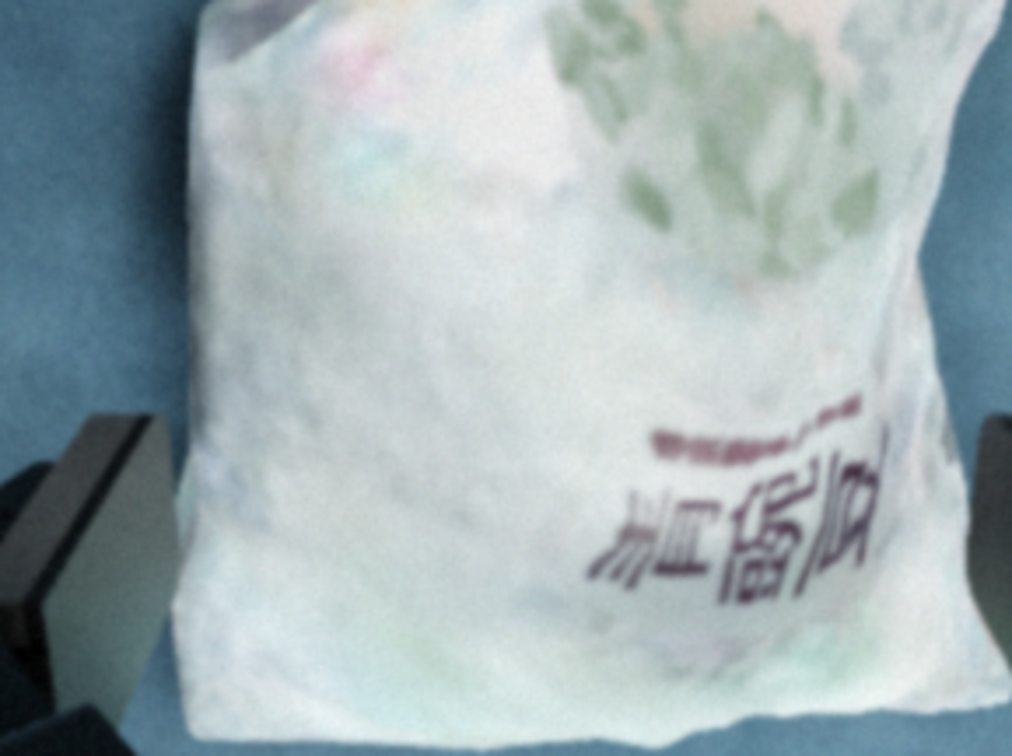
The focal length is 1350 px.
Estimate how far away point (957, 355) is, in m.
0.183
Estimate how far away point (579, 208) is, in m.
0.128
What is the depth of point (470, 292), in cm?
12.9
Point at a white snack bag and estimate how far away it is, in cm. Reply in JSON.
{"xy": [565, 138], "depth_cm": 13.0}
